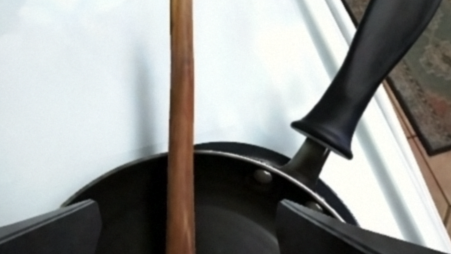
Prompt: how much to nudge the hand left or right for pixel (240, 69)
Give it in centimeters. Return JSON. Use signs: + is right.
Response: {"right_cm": 3.4}

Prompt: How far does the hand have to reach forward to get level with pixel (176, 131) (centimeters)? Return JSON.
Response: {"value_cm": 7.7}

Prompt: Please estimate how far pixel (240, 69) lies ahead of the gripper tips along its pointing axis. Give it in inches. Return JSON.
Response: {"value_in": 6.7}

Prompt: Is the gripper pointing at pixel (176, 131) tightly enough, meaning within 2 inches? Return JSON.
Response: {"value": true}

